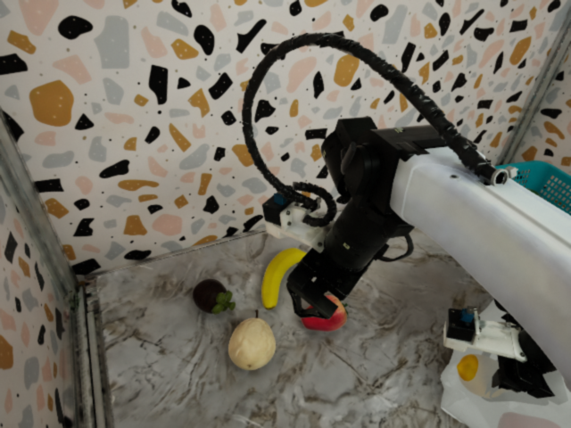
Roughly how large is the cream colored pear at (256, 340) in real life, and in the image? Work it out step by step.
Real span ≈ 7.3 cm
Edges: (232, 361), (270, 329)
Apparent span = √((270 − 232)² + (361 − 329)²) = 50 px
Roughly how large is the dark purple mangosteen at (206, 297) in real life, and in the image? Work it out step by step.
Real span ≈ 6.3 cm
Edges: (193, 301), (230, 291)
Apparent span = √((230 − 193)² + (301 − 291)²) = 38 px
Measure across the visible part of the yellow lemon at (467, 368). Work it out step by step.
Real span ≈ 3.5 cm
Edges: (459, 376), (477, 359)
Apparent span = √((477 − 459)² + (376 − 359)²) = 25 px
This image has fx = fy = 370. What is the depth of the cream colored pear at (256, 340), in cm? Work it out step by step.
Distance = focal length × real span ÷ apparent span = 370 × 7.3 ÷ 50 = 54.0 cm
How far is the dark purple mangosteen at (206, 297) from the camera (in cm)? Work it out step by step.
Distance = focal length × real span ÷ apparent span = 370 × 6.3 ÷ 38 = 61.3 cm
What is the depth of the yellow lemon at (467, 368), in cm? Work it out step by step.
Distance = focal length × real span ÷ apparent span = 370 × 3.5 ÷ 25 = 51.8 cm
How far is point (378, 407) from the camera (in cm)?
53.9
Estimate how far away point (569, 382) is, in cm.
16.9
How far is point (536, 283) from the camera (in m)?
0.186
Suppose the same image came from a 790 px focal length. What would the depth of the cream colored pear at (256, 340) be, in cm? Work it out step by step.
Distance = focal length × real span ÷ apparent span = 790 × 7.3 ÷ 50 = 115.3 cm
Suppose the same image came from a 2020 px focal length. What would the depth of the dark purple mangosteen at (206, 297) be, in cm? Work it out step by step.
Distance = focal length × real span ÷ apparent span = 2020 × 6.3 ÷ 38 = 334.9 cm
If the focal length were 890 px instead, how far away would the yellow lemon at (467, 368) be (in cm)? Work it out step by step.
Distance = focal length × real span ÷ apparent span = 890 × 3.5 ÷ 25 = 124.6 cm
